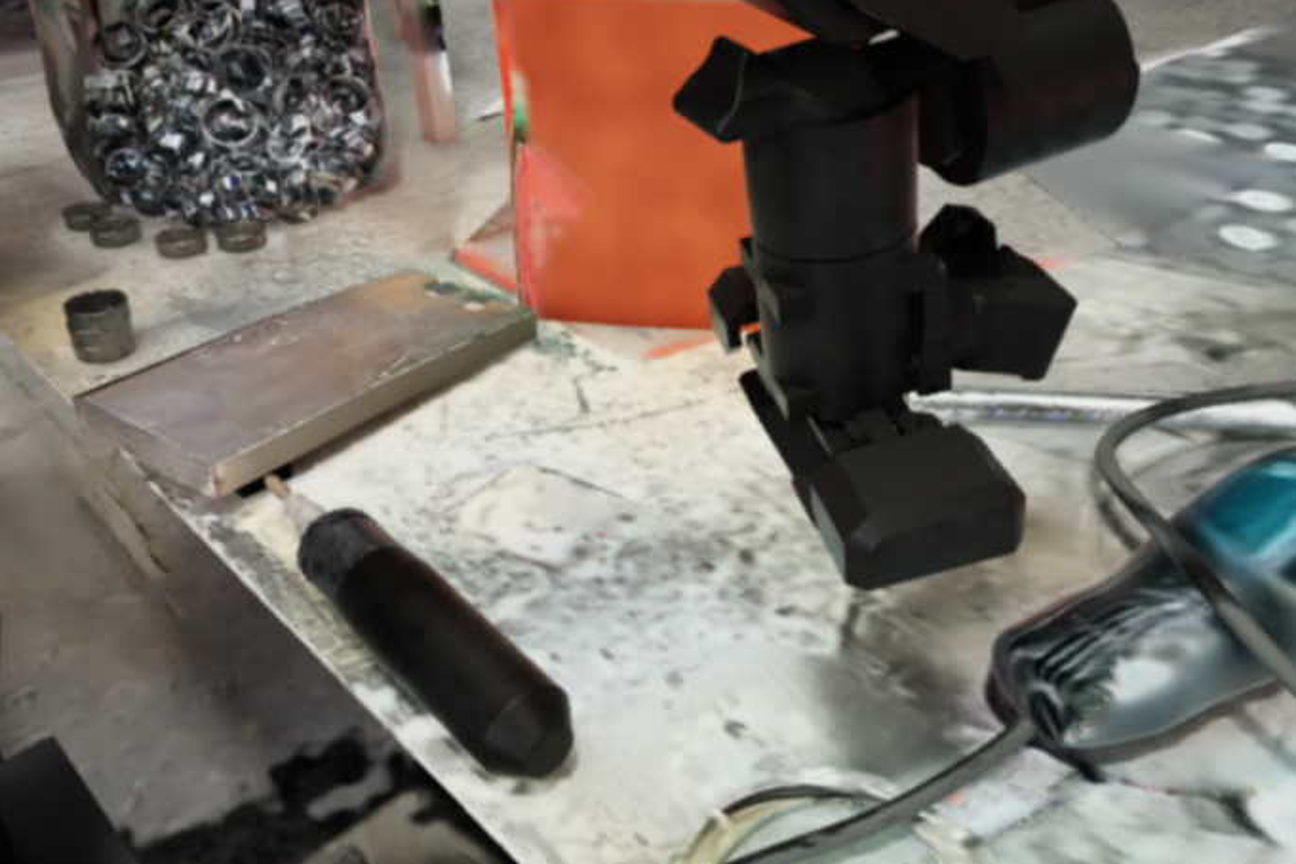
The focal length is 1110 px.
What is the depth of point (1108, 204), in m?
0.975
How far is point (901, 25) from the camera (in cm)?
31.0
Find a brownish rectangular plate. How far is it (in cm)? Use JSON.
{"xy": [196, 398], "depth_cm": 63.2}
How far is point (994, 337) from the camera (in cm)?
39.7
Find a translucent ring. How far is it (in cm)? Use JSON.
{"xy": [965, 855], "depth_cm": 42.1}
